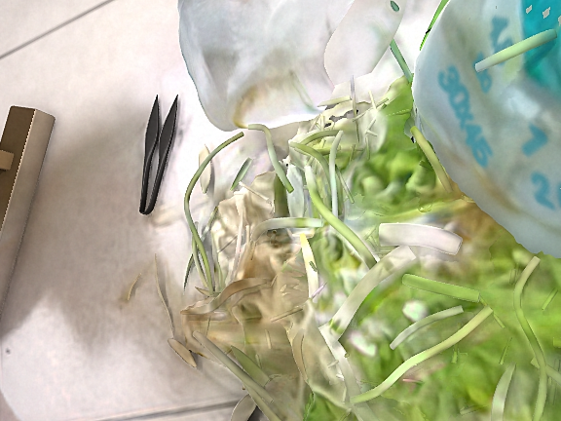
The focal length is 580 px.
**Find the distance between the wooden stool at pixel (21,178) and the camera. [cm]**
57.4 centimetres

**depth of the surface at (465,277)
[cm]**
33.1 centimetres

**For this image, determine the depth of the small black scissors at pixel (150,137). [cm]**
52.7 centimetres

